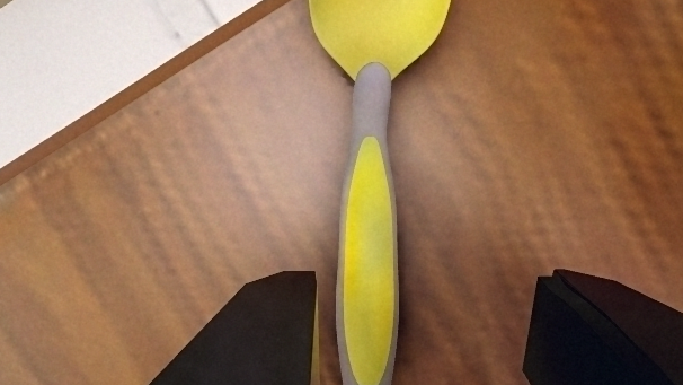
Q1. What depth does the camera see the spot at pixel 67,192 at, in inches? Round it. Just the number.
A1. 5

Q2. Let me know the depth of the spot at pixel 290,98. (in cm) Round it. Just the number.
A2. 13

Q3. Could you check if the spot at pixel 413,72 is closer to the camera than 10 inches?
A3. Yes.

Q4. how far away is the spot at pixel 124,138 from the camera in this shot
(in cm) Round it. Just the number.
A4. 13

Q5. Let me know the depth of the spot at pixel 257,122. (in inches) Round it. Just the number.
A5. 5

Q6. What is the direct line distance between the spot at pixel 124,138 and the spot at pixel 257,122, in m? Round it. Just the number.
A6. 0.04

